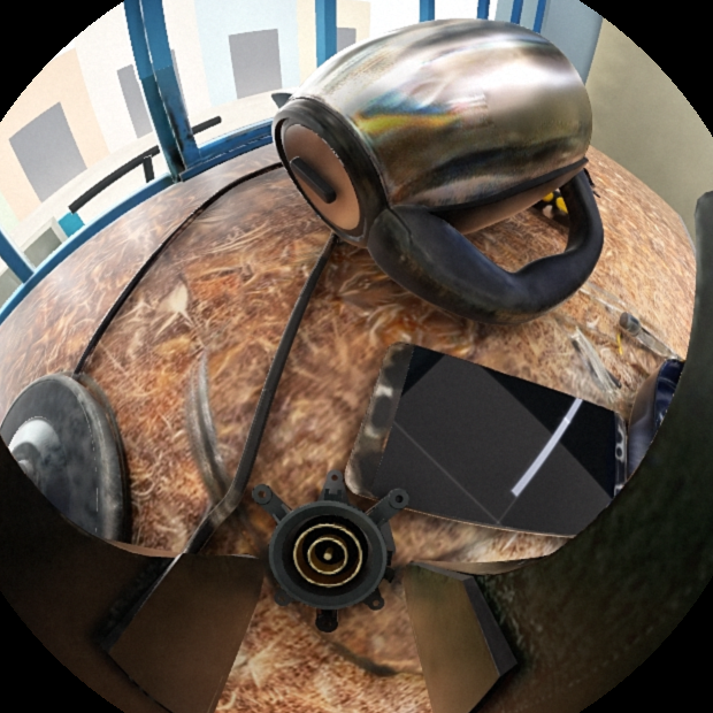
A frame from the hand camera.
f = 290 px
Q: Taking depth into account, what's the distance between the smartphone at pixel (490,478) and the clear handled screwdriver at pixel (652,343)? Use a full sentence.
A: The distance of the smartphone at pixel (490,478) from the clear handled screwdriver at pixel (652,343) is about 7.3 inches.
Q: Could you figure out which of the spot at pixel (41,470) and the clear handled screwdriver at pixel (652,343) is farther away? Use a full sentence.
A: Comparing the spot at pixel (41,470) with the clear handled screwdriver at pixel (652,343), the object at greater depth is the clear handled screwdriver at pixel (652,343).
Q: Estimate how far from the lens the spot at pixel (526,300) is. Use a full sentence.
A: The distance from the camera to the spot at pixel (526,300) comes out to 5.0 inches.
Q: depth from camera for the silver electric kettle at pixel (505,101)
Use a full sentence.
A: The silver electric kettle at pixel (505,101) is at a depth of 3.2 inches.
